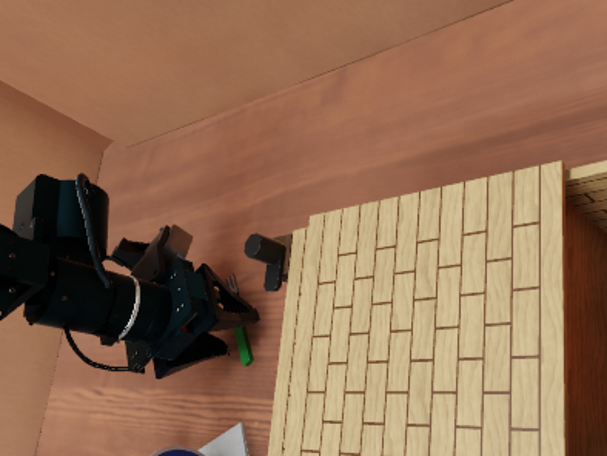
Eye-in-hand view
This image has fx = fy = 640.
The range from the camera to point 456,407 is thirty centimetres.
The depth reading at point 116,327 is fifty-seven centimetres.
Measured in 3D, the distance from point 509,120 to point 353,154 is seventeen centimetres.
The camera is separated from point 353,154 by sixty-four centimetres.
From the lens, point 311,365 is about thirty-seven centimetres away.
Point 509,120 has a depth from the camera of fifty-one centimetres.
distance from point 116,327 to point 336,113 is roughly thirty centimetres
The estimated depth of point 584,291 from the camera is thirty-three centimetres.
